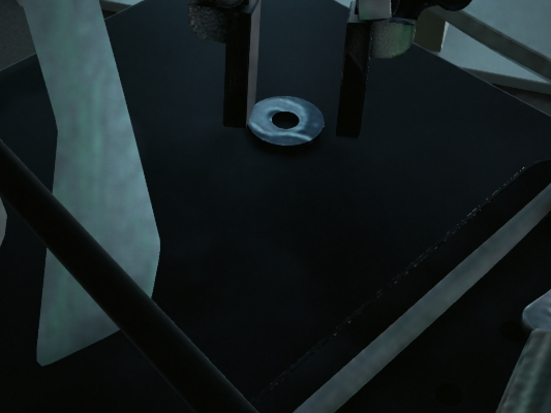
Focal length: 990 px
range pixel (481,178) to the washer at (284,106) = 7 cm
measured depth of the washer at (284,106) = 32 cm
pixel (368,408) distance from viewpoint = 22 cm
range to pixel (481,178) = 31 cm
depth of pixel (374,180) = 30 cm
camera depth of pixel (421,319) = 22 cm
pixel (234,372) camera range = 25 cm
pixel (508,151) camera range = 32 cm
